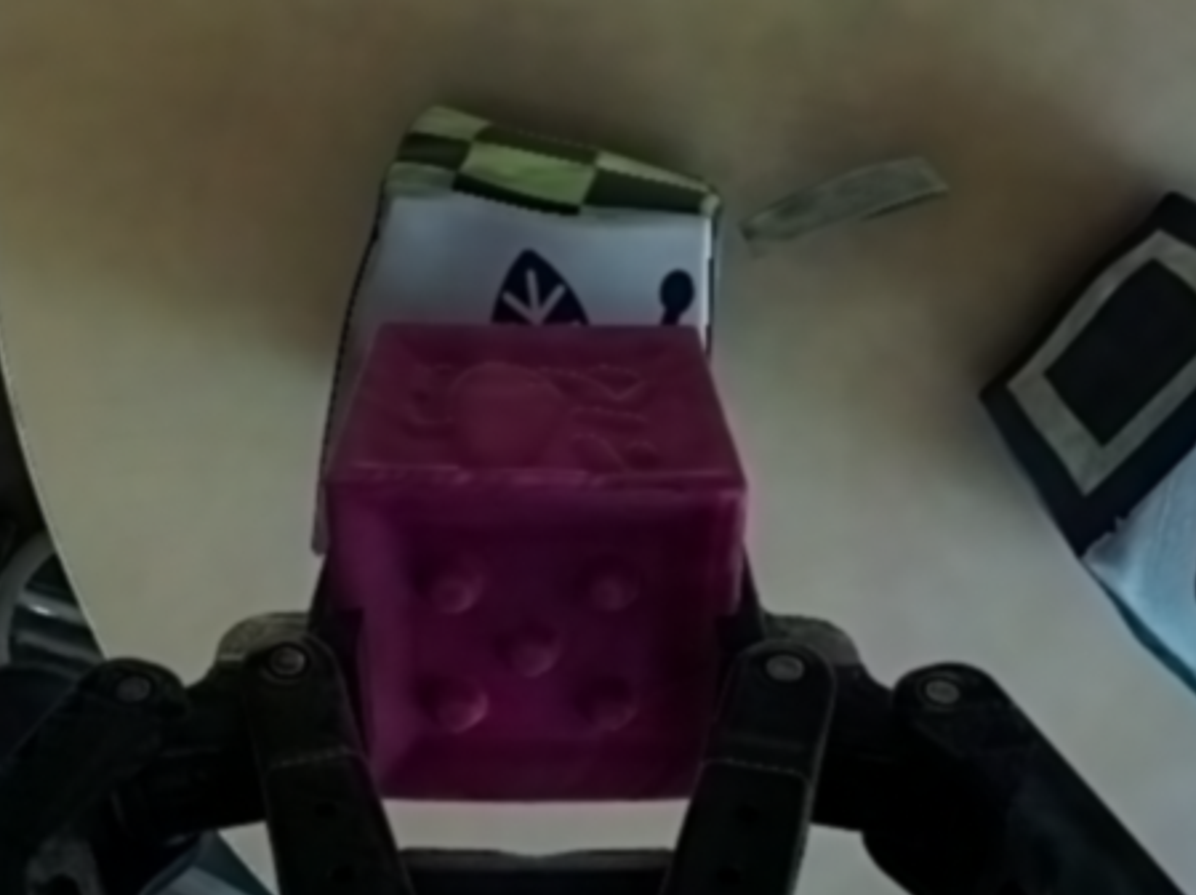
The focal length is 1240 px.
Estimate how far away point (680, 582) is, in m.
0.161
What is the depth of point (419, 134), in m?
0.248
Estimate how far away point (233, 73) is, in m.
0.281
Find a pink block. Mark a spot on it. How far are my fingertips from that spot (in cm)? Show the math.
Where the fingertips would meet: at (536, 546), depth ≈ 19.3 cm
Pink block: at (488, 534), depth ≈ 16.0 cm
Forward = object depth - fingertip depth = 16.0 - 19.3 = -3.3 cm
Right of the fingertips ≈ -0.6 cm
Down from the fingertips ≈ -0.7 cm
Straight-line distance = sqrt(forward^2 + right^2 + down^2) = sqrt((-3.3)^2 + (-0.6)^2 + (-0.7)^2) = 3.4 cm
